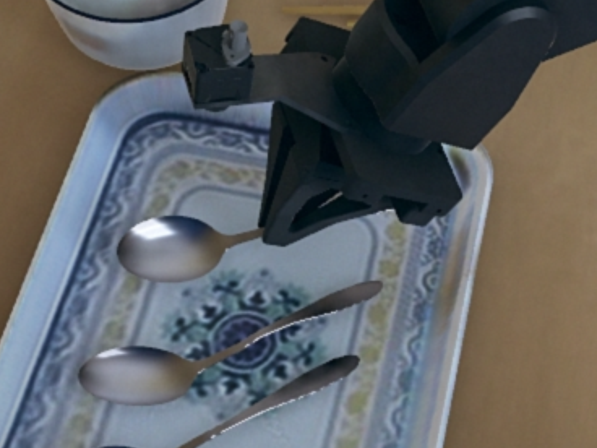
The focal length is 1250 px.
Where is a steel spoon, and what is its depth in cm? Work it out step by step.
Position in the image: (151, 257)
Endpoints: (190, 217), (190, 280)
Apparent span = 280 - 217 = 63 px
Real span ≈ 3.4 cm
Distance = focal length * real span / apparent span = 1250 * 3.4 / 63 = 67.5 cm
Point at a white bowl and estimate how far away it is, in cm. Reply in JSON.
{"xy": [81, 28], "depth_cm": 69.0}
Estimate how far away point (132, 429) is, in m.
0.62
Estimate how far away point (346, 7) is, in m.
0.76
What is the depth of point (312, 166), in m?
0.57
